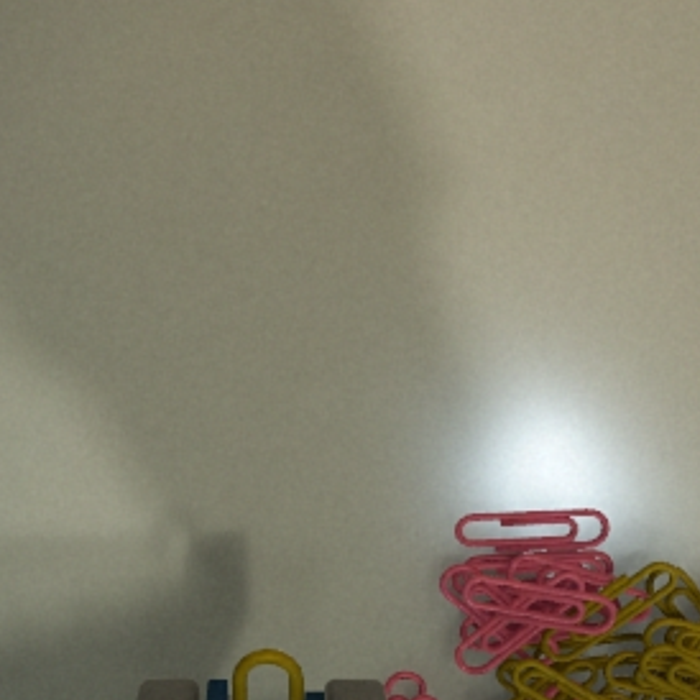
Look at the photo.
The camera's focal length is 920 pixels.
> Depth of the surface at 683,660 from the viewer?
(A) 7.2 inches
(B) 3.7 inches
A
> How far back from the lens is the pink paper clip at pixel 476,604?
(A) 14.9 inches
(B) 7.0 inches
B
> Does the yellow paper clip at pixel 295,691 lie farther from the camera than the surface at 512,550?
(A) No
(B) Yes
A
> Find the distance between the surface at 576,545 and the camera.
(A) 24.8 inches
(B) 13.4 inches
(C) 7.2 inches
C
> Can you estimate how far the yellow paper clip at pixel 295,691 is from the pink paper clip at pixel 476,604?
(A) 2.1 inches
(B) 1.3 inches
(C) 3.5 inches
C
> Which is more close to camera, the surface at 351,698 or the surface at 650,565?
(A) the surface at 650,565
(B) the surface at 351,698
B
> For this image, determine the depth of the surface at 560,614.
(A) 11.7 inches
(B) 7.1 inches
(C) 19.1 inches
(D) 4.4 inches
B
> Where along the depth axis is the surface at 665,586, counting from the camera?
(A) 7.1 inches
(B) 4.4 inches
A
